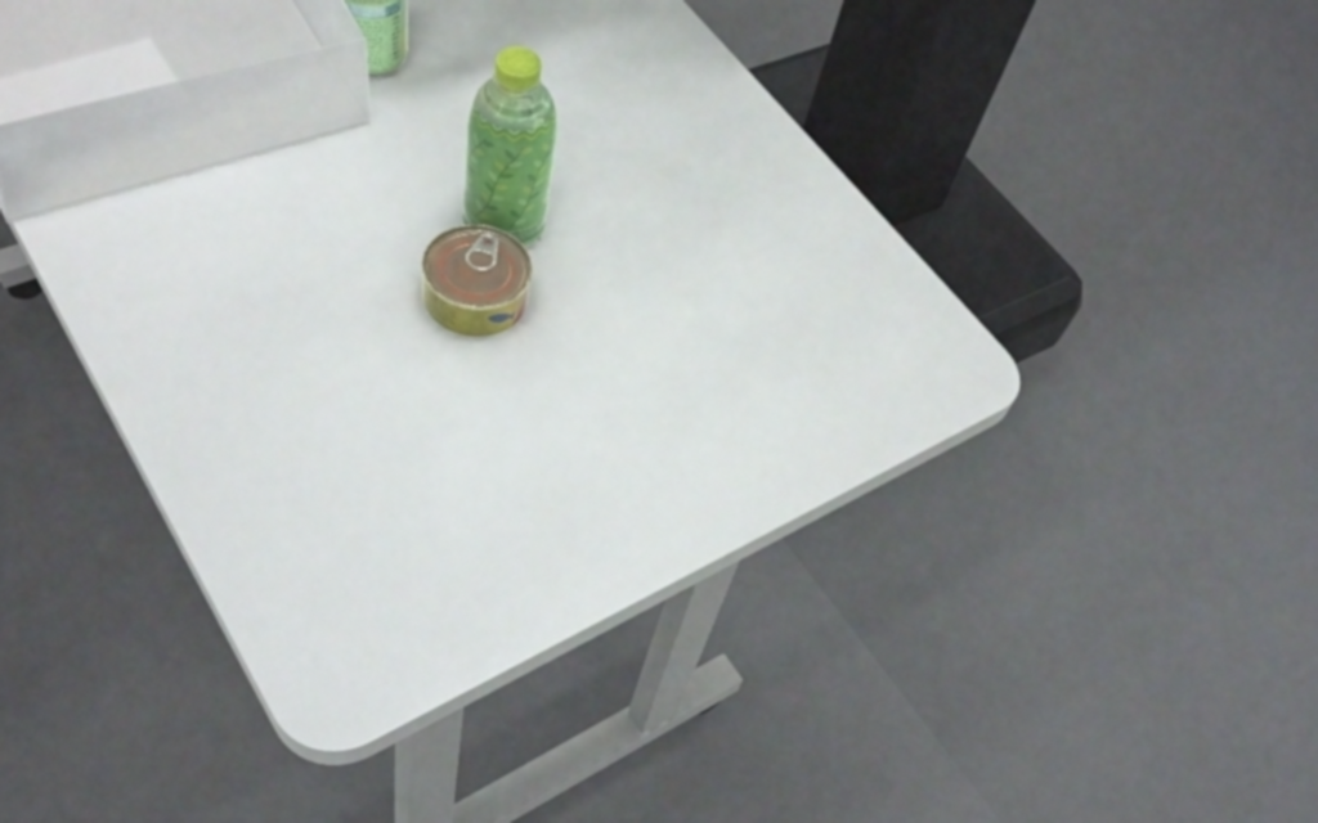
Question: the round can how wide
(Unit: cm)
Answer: ~7.3 centimetres.

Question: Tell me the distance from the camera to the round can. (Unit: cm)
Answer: ~93.4 centimetres.

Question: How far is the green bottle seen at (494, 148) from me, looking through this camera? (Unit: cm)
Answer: ~92.2 centimetres.

